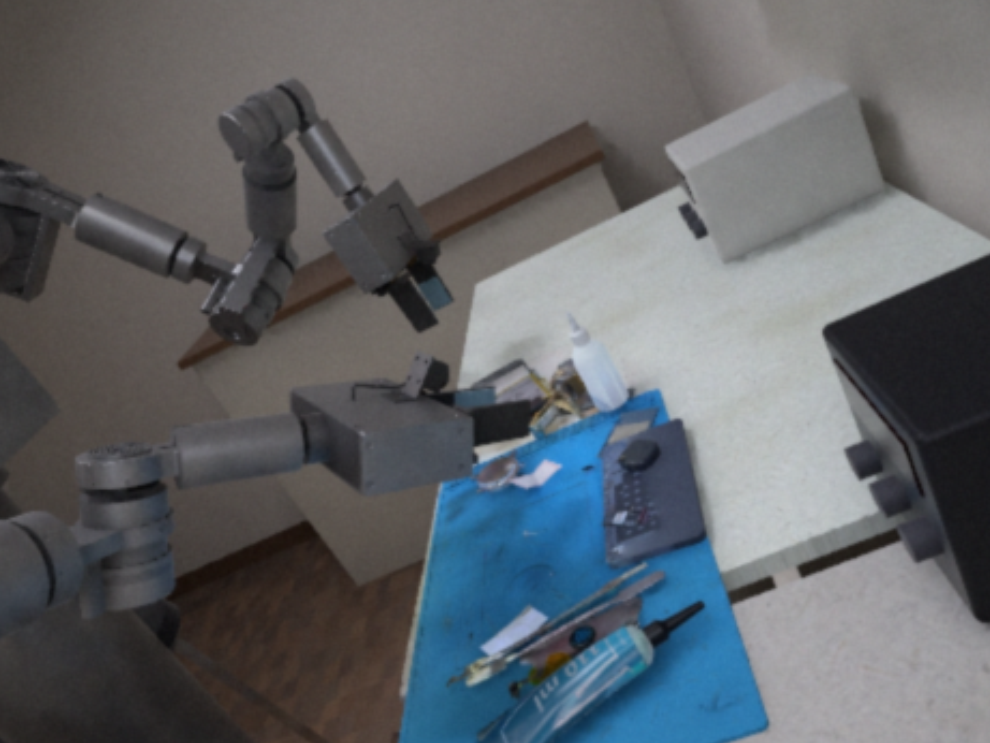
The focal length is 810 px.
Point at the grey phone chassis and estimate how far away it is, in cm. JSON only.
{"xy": [668, 510], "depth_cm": 61.8}
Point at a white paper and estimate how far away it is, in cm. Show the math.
Location: (531, 621)
Edges: (488, 654), (540, 612)
Size in pixels = sqrt((540 - 488)^2 + (654 - 612)^2) = 67 px
Actual size: about 4.8 cm
Depth = focal length * actual size / size in pixels = 810 * 4.8 / 67 = 58.0 cm
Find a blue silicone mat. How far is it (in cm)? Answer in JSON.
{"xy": [688, 671], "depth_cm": 49.2}
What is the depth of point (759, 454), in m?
0.64
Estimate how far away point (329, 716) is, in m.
2.06
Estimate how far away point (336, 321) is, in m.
2.13
